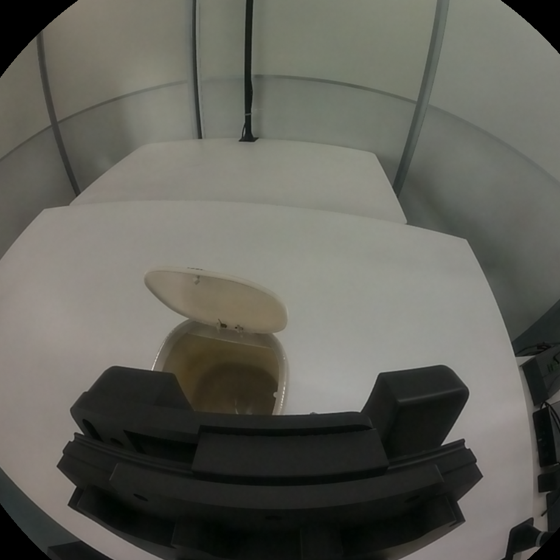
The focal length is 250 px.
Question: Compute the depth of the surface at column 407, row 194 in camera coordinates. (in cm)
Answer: 113.2 cm

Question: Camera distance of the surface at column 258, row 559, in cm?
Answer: 2.1 cm

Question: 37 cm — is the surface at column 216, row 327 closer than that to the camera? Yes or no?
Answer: yes

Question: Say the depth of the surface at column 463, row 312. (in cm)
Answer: 41.9 cm

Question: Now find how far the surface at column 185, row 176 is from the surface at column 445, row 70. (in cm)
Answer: 115.5 cm

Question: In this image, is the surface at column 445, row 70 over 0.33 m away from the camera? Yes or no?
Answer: yes

